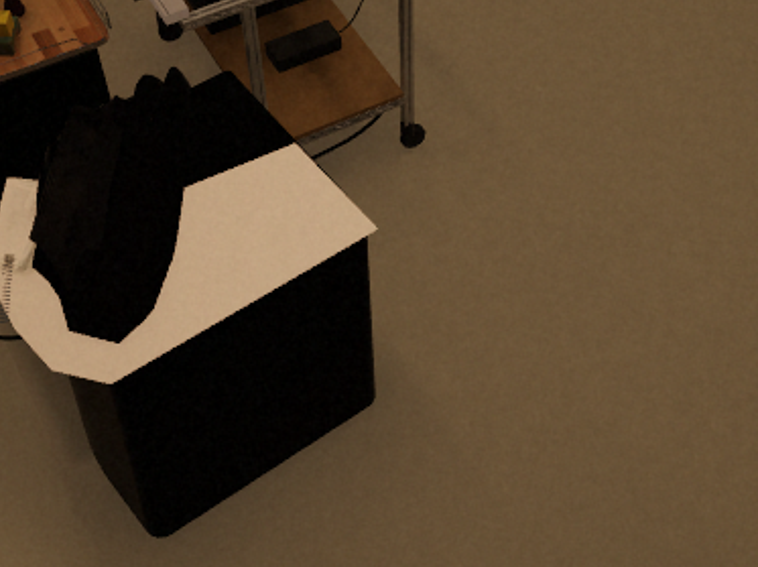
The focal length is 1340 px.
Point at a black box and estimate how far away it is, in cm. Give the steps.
Pixel: (261, 238)
Endpoints: (63, 373), (343, 192)
Size in the image = √((343 - 63)² + (373 - 192)²) = 333 px
Physical size ≈ 47.9 cm
Distance = focal length × physical size / size in the image = 1340 × 47.9 / 333 = 192.8 cm
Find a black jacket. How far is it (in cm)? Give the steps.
Pixel: (94, 226)
Endpoints: (36, 188), (180, 210)
Size in the image = √((180 - 36)² + (210 - 188)²) = 146 px
Physical size ≈ 21.8 cm
Distance = focal length × physical size / size in the image = 1340 × 21.8 / 146 = 200.1 cm
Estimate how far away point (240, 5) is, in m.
2.20
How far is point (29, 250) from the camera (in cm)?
192.3
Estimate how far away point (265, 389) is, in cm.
208.5
